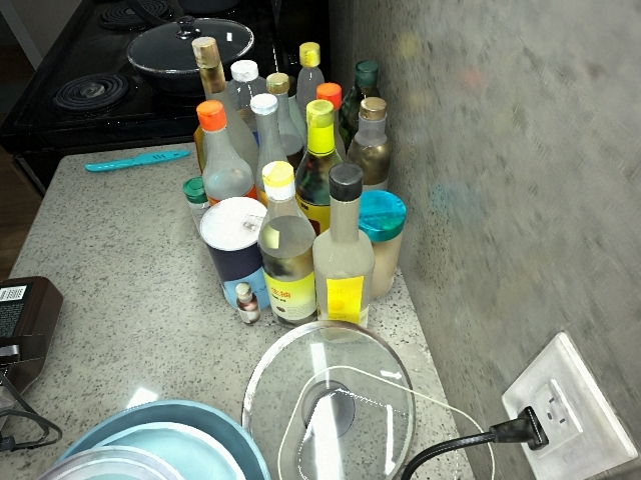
**Question:** Tell me how far into the scene pixel (x=534, y=429) sits, measured from the camera. Round it.
**Answer:** 27 centimeters

**Question:** How far away does pixel (x=527, y=432) sit from the point where this was shot? Round it.
**Answer:** 27 centimeters

**Question:** Estimate the camera's range to the sauce bottle at (x=281, y=229). Round it.
**Answer:** 41 centimeters

